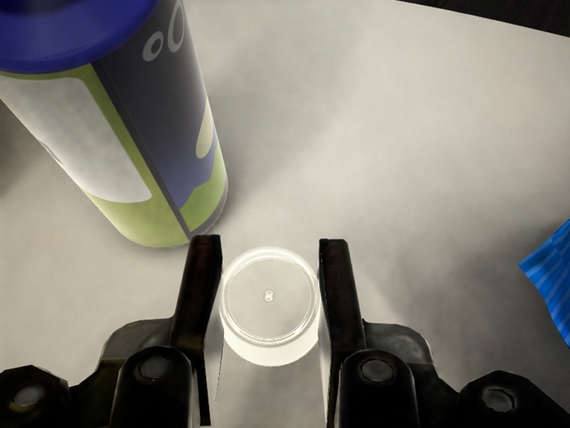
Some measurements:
The spot at pixel (225, 367) or the short clear cylinder seen at (267, 293), farther from camera?
[a] the spot at pixel (225, 367)
[b] the short clear cylinder seen at (267, 293)

a

Say whether the spot at pixel (47, 258) sits closer to the lens than the spot at pixel (134, 217) does.
[a] No
[b] Yes

a

At what distance from the camera does the spot at pixel (242, 205) appear?
[a] 0.063 m
[b] 0.126 m
[c] 0.031 m
[d] 0.254 m

d

What distance separates the short clear cylinder seen at (267, 293) from the spot at pixel (134, 217)?
[a] 0.145 m
[b] 0.097 m

b

The spot at pixel (237, 129) and the spot at pixel (186, 154): which of them is farther from the lens?
[a] the spot at pixel (237, 129)
[b] the spot at pixel (186, 154)

a

What's the depth of the spot at pixel (438, 281) in this frame?
[a] 0.433 m
[b] 0.137 m
[c] 0.244 m
[d] 0.769 m

c

How far is the spot at pixel (225, 367) away from the spot at pixel (237, 129)?
[a] 0.364 m
[b] 0.191 m
[c] 0.052 m
[d] 0.100 m

d

